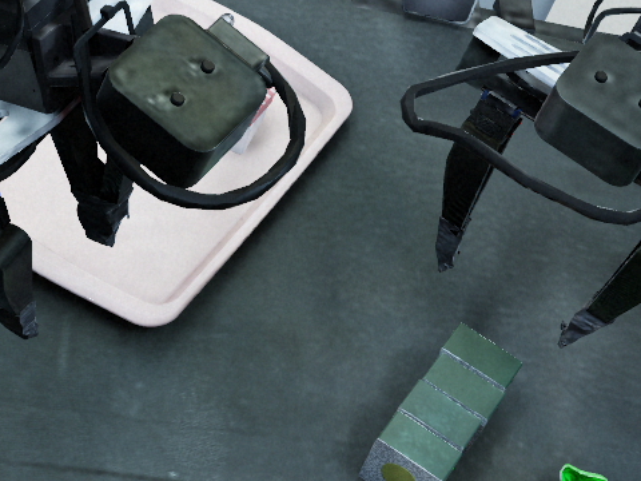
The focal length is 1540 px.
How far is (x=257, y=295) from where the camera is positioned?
2.681 ft

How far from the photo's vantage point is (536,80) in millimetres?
734

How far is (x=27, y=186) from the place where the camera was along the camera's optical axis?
820 millimetres

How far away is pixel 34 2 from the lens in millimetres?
555

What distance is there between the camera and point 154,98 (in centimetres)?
53.7

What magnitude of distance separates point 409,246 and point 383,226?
0.060ft

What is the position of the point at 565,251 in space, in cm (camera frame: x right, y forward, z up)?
(14.1, 89.1, -0.7)

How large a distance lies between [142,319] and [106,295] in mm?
22

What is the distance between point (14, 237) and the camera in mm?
596

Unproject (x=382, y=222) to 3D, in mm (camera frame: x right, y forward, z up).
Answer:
(35, 870, 10)

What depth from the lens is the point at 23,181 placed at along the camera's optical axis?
82.2 cm

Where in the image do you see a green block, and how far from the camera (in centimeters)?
(484, 408), 76.2 centimeters

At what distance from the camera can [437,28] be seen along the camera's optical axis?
3.206 feet
